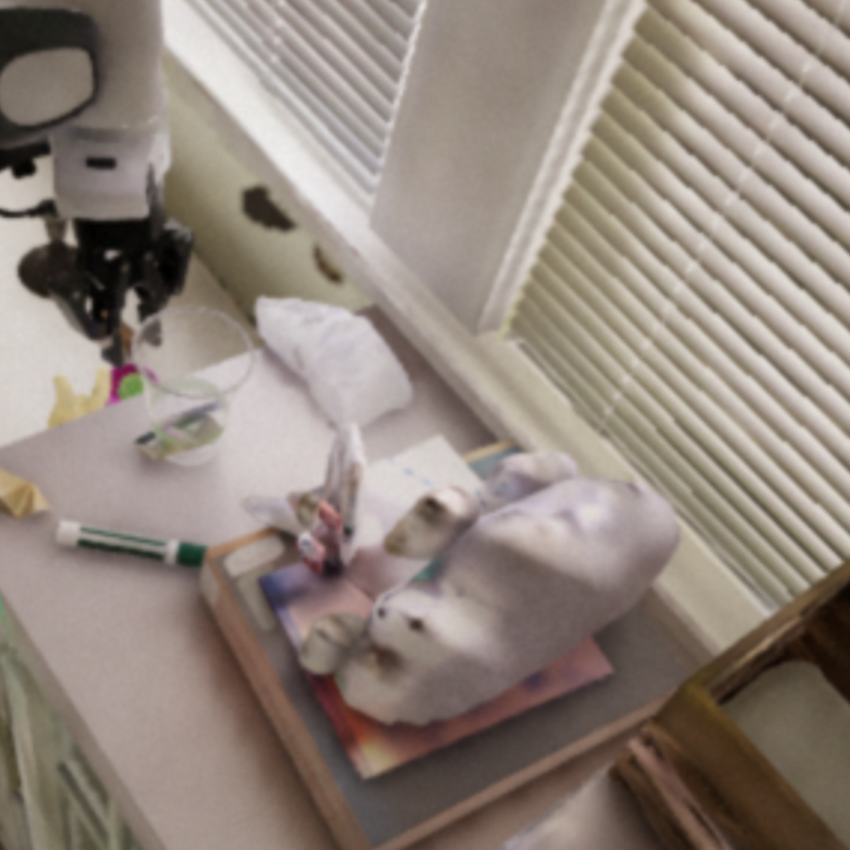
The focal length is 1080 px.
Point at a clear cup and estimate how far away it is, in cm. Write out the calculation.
Location: (189, 407)
Opposite edges: (179, 307), (218, 441)
Size in pixels = sqrt((218 - 179)**2 + (441 - 307)**2) = 140 px
Physical size ~ 10.7 cm
Distance from the camera = focal length * physical size / size in pixels = 1080 * 10.7 / 140 = 82.5 cm
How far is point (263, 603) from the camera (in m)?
0.774
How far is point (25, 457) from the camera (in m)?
0.865
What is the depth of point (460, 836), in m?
0.763
